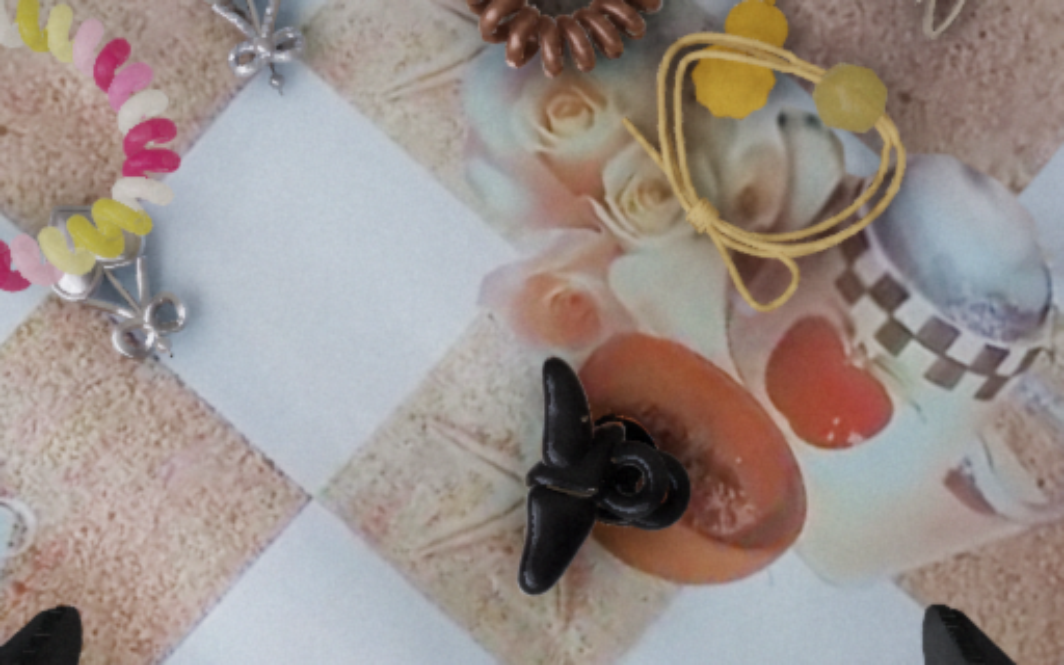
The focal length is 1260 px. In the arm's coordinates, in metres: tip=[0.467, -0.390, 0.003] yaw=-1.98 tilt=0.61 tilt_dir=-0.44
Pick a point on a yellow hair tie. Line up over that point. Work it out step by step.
Yellow hair tie: pixel (749, 28)
Spot straight below the gripper: (505, 527)
Error right in the picture: about 0.050 m
Error up in the picture: about 0.103 m
Picture right, in the arm's axes = (cos(yaw), sin(yaw)) = (cos(-1.98), sin(-1.98)) = (-0.398, -0.917)
Picture up, in the arm's axes = (-sin(yaw), cos(yaw)) = (0.917, -0.398)
Move = error right * picture right + error up * picture up = 0.050 * (-0.398, -0.917) + 0.103 * (0.917, -0.398) = (0.075, -0.087) m
New position = tip + move = (0.467, -0.390) + (0.075, -0.087) = (0.542, -0.477) m
Length of the move = sqrt(0.075^2 + (-0.087)^2) = 0.115 m
Lined up before moving (within 0.02 m)? 0.115 >= 0.02, so no
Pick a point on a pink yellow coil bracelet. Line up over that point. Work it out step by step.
Pink yellow coil bracelet: pixel (61, 264)
Spot straight below the gripper: (505, 527)
Error right in the picture: about -0.084 m
Error up in the picture: about 0.050 m
Picture right, in the arm's axes = (cos(yaw), sin(yaw)) = (cos(-1.98), sin(-1.98)) = (-0.398, -0.917)
Picture up, in the arm's axes = (-sin(yaw), cos(yaw)) = (0.917, -0.398)
Move = error right * picture right + error up * picture up = -0.084 * (-0.398, -0.917) + 0.050 * (0.917, -0.398) = (0.079, 0.057) m
New position = tip + move = (0.467, -0.390) + (0.079, 0.057) = (0.546, -0.333) m
Length of the move = sqrt(0.079^2 + 0.057^2) = 0.097 m
Lined up before moving (within 0.02 m)? 0.097 >= 0.02, so no
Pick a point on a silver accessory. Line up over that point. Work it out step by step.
Silver accessory: pixel (146, 318)
Spot straight below the gripper: (505, 527)
Error right in the picture: about -0.071 m
Error up in the picture: about 0.041 m
Picture right, in the arm's axes = (cos(yaw), sin(yaw)) = (cos(-1.98), sin(-1.98)) = (-0.398, -0.917)
Picture up, in the arm's axes = (-sin(yaw), cos(yaw)) = (0.917, -0.398)
Move = error right * picture right + error up * picture up = -0.071 * (-0.398, -0.917) + 0.041 * (0.917, -0.398) = (0.066, 0.049) m
New position = tip + move = (0.467, -0.390) + (0.066, 0.049) = (0.533, -0.341) m
Length of the move = sqrt(0.066^2 + 0.049^2) = 0.082 m
Lined up before moving (within 0.02 m)? 0.082 >= 0.02, so no
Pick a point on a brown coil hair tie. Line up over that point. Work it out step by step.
Brown coil hair tie: pixel (537, 32)
Spot straight below the gripper: (505, 527)
Error right in the picture: about 0.006 m
Error up in the picture: about 0.099 m
Picture right, in the arm's axes = (cos(yaw), sin(yaw)) = (cos(-1.98), sin(-1.98)) = (-0.398, -0.917)
Picture up, in the arm's axes = (-sin(yaw), cos(yaw)) = (0.917, -0.398)
Move = error right * picture right + error up * picture up = 0.006 * (-0.398, -0.917) + 0.099 * (0.917, -0.398) = (0.088, -0.045) m
New position = tip + move = (0.467, -0.390) + (0.088, -0.045) = (0.555, -0.435) m
Length of the move = sqrt(0.088^2 + (-0.045)^2) = 0.099 m
Lined up before moving (within 0.02 m)? 0.099 >= 0.02, so no
